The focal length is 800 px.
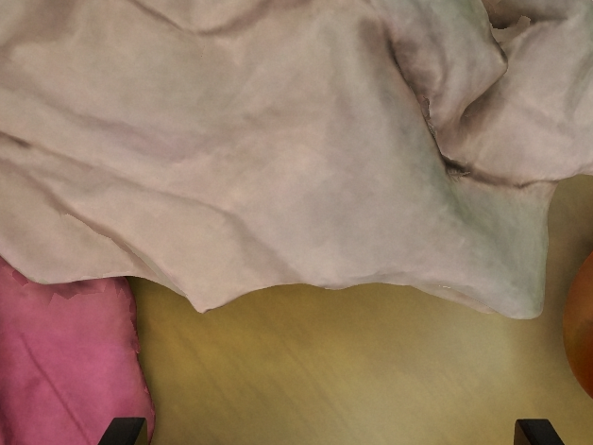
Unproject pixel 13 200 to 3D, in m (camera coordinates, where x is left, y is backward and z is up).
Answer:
(0.102, -0.293, 0.008)

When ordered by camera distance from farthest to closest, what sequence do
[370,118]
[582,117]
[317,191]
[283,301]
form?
[283,301]
[582,117]
[317,191]
[370,118]

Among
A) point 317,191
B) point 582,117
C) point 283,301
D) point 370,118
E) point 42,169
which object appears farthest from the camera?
point 283,301

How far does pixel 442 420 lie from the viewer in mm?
342

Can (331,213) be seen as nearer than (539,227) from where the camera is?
Yes

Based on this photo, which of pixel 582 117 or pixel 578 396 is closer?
pixel 582 117

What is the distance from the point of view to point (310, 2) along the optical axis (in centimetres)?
21.8

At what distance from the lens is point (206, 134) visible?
233 millimetres

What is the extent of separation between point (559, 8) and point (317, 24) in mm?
85

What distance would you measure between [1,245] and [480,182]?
0.574ft

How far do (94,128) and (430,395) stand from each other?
0.590 feet

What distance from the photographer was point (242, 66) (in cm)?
22.3

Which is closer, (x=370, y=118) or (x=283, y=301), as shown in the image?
(x=370, y=118)

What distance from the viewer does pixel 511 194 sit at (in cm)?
24.4

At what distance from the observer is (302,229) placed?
24.1 cm

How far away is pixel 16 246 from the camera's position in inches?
11.72

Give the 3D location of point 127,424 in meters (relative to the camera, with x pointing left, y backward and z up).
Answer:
(0.035, -0.169, -0.042)

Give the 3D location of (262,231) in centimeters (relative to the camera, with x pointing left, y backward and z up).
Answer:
(1.1, -25.7, -0.3)

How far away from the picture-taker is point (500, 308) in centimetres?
24.4

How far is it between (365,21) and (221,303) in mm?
113

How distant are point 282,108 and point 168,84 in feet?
0.11

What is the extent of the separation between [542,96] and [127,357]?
0.19m

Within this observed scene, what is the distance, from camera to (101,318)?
12.49 inches
